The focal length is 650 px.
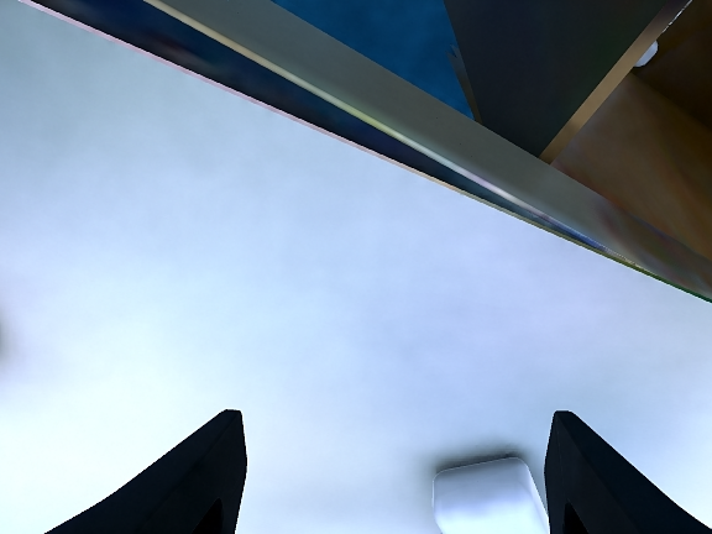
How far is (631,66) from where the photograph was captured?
0.20 metres

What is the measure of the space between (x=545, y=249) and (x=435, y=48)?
749 mm

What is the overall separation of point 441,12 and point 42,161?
2.489ft

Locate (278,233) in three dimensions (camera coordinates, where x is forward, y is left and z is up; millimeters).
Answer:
(192, 22, 10)

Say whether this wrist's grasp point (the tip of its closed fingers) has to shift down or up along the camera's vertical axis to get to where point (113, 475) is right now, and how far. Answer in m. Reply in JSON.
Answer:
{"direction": "down", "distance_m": 0.061}

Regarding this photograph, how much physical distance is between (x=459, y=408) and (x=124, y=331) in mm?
124

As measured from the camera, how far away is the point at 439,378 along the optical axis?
235mm

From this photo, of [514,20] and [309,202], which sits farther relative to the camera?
[514,20]

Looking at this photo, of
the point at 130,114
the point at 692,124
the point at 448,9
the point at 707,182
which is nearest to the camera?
the point at 130,114

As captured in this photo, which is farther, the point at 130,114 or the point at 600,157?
the point at 600,157

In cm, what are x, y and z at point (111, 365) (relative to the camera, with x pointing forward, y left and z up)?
(23.8, 8.7, -3.5)

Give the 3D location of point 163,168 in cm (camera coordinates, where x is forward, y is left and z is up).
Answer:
(17.8, 5.1, 2.6)

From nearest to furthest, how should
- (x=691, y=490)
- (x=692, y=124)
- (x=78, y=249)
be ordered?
(x=78, y=249)
(x=691, y=490)
(x=692, y=124)

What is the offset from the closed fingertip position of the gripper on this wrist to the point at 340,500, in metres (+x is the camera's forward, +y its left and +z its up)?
(0.186, 0.014, -0.077)

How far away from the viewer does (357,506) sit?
0.995 ft

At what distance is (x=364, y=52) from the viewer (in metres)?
0.89

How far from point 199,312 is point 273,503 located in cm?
13.0

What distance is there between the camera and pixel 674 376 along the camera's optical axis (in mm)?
229

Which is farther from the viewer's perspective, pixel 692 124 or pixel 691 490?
pixel 692 124

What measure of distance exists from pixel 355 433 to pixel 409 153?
5.17 inches

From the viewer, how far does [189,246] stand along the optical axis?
0.646 ft

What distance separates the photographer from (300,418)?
0.840 ft

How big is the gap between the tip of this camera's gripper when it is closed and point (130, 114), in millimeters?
107

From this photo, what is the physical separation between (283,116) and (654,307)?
131 millimetres

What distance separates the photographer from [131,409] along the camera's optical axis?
0.26 metres

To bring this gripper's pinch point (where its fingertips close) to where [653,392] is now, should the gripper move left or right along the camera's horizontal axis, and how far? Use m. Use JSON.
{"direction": "right", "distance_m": 0.103}

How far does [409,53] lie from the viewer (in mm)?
886
